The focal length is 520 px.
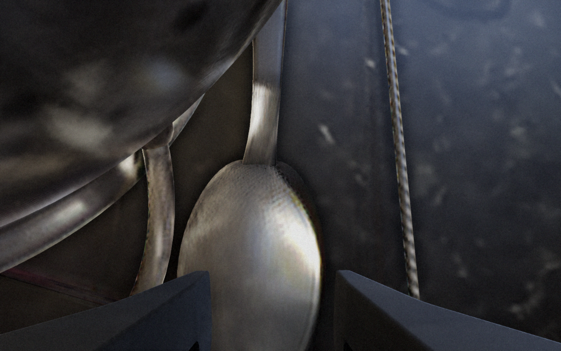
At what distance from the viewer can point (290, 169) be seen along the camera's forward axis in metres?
0.142

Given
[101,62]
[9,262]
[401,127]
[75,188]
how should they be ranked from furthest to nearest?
[401,127] > [9,262] > [75,188] > [101,62]

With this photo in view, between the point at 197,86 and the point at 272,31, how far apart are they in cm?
7.4

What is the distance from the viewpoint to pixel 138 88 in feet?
0.201

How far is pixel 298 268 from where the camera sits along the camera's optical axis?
0.419ft

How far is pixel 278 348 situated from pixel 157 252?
0.122 ft

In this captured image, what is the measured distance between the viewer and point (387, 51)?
0.475 ft

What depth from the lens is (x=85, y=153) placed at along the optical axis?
69mm

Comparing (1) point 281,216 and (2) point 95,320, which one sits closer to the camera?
(2) point 95,320

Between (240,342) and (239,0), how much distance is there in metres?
0.084

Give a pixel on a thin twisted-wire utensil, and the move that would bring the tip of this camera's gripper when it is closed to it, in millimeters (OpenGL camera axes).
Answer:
(401, 158), offset (33, 29, -36)

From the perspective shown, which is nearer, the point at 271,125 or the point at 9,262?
the point at 9,262

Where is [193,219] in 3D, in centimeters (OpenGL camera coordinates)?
(-2.3, -1.2, -13.6)

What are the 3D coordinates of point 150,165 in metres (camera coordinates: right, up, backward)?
(-0.032, 0.003, -0.128)

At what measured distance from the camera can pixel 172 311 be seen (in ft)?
0.223

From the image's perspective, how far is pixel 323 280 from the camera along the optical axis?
13.1 centimetres

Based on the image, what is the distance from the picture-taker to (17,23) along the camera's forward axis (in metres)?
0.041
